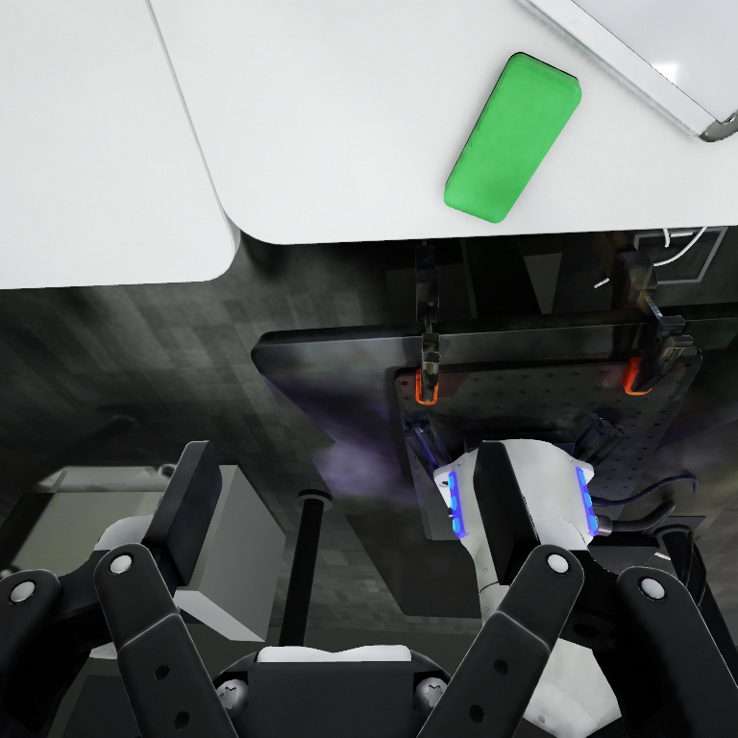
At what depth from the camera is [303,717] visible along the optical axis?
0.077 meters

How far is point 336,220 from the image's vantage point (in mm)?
396

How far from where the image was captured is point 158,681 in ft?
0.249

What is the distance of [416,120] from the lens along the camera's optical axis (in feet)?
1.087

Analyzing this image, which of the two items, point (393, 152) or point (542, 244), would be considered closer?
point (393, 152)

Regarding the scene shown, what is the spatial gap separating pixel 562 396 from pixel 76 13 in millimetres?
527

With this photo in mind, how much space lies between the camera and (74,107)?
1.123ft

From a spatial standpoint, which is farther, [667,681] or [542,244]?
[542,244]

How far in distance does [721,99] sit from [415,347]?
0.972 feet

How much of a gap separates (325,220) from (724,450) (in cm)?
56.1

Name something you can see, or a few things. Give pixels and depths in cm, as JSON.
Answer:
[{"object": "green eraser", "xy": [504, 145], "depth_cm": 32.2}]

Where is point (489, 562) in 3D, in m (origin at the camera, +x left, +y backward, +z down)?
(-0.121, -0.434, 0.194)

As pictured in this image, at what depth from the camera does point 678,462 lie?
0.572 meters

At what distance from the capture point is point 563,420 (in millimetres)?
507

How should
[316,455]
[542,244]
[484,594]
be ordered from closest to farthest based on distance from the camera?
[484,594]
[316,455]
[542,244]

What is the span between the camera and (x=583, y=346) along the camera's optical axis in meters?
0.435

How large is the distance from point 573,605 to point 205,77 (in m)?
0.386

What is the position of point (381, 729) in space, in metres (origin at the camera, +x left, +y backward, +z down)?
(-0.002, -0.075, 0.063)
